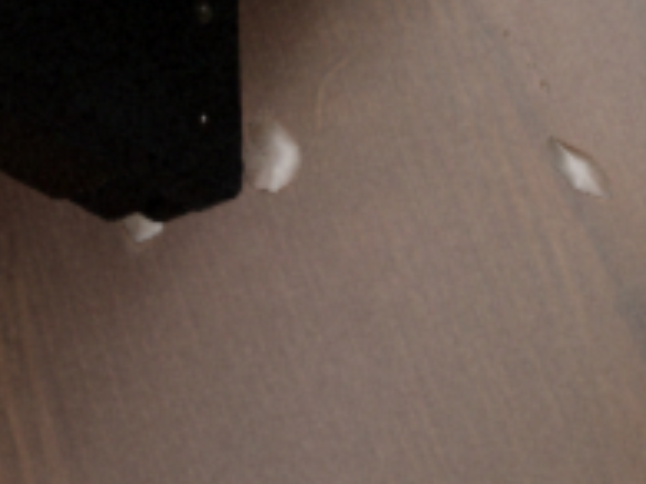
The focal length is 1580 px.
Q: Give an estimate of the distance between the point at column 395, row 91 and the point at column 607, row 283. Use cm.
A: 9.3
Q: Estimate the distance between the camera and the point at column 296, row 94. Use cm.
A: 51.6
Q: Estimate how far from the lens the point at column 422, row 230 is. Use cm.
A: 51.5
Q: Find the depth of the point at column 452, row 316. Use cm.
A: 50.9
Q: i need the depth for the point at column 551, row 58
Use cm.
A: 55.7
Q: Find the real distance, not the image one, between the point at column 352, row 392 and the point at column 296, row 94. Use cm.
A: 9.9
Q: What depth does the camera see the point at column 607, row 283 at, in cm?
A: 53.4
